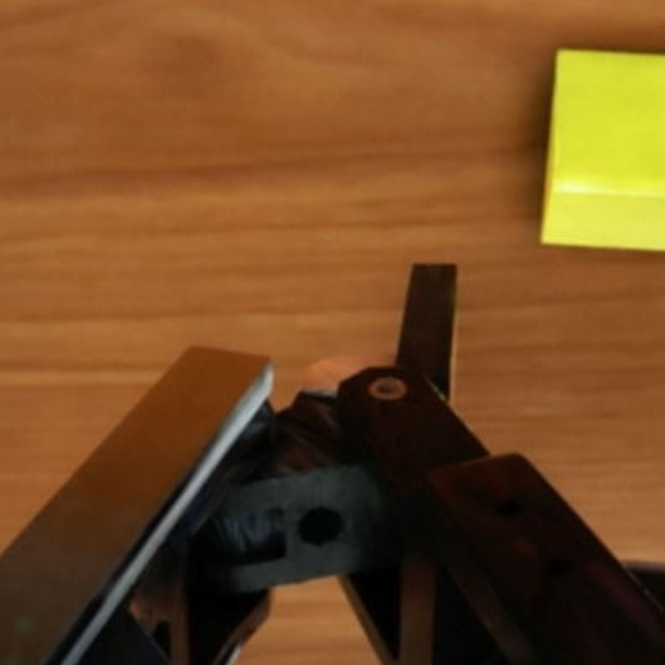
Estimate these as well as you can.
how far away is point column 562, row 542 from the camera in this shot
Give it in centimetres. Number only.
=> 9.3
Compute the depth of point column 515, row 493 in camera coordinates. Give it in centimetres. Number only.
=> 9.9
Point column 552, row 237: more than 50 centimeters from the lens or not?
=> No.
